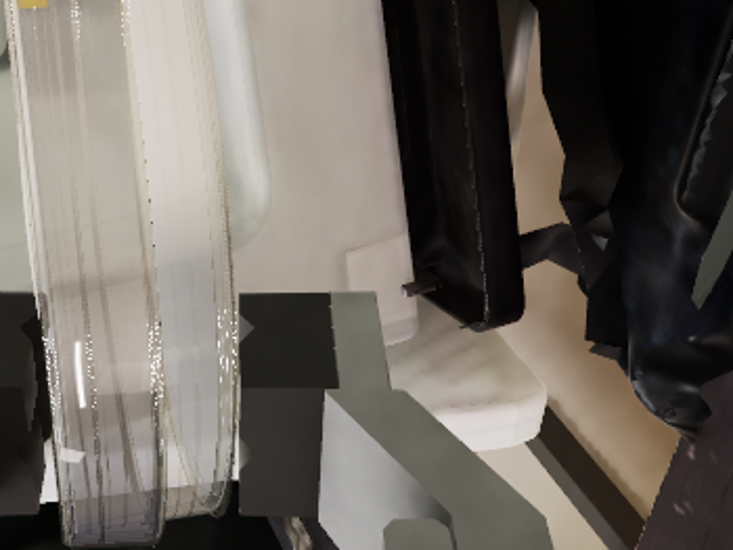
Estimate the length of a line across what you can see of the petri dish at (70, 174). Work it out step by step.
Real size ≈ 1.2 cm
Opposite edges: (21, 176), (146, 163)
Size in pixels = √((146 - 21)² + (176 - 163)²) = 126 px
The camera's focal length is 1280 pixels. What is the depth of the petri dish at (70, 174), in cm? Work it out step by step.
Distance from the camera = focal length · real size / size in pixels = 1280 · 1.2 / 126 = 12.2 cm
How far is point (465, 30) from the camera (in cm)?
25.7
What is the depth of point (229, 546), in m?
1.209
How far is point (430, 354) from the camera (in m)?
0.339
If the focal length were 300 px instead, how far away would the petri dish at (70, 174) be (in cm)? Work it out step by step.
Distance from the camera = focal length · real size / size in pixels = 300 · 1.2 / 126 = 2.9 cm
